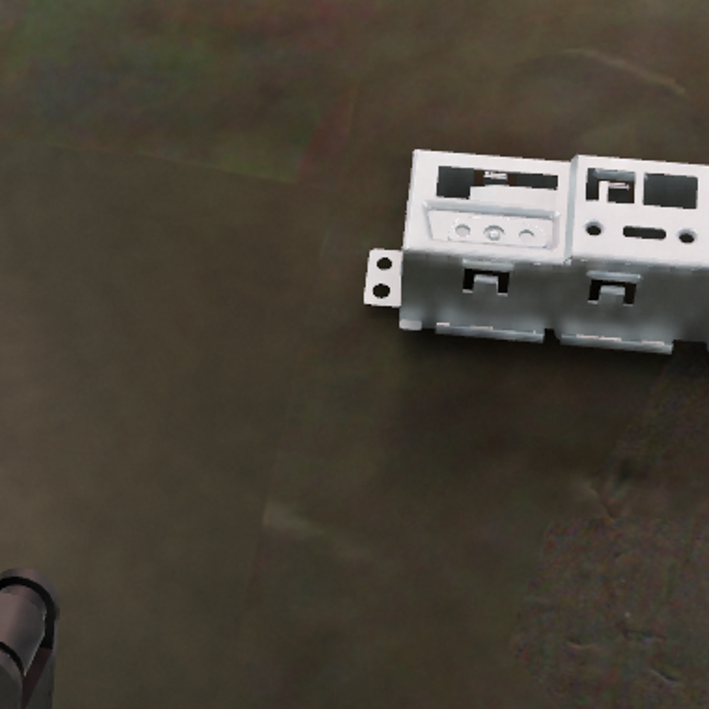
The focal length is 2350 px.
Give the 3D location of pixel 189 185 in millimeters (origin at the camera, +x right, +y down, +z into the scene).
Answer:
(-35, -36, 496)

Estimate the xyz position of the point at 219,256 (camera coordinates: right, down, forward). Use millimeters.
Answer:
(-28, -20, 485)

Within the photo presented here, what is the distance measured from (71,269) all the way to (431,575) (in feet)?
0.336

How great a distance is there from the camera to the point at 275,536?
447mm

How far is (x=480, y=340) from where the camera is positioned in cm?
47.3

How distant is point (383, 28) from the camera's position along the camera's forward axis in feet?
1.713

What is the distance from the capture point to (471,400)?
1.526 feet

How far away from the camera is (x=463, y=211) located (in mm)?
460

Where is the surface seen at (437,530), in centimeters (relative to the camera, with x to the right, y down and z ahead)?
(1.6, 3.4, 44.8)

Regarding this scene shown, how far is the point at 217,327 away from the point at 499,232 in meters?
0.061

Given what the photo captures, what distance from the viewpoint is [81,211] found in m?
0.492

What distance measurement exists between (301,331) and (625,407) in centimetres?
6.7

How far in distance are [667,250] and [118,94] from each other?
132mm

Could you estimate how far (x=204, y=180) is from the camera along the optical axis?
497 millimetres

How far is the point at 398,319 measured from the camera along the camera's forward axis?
476mm

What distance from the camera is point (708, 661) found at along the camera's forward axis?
1.418 feet
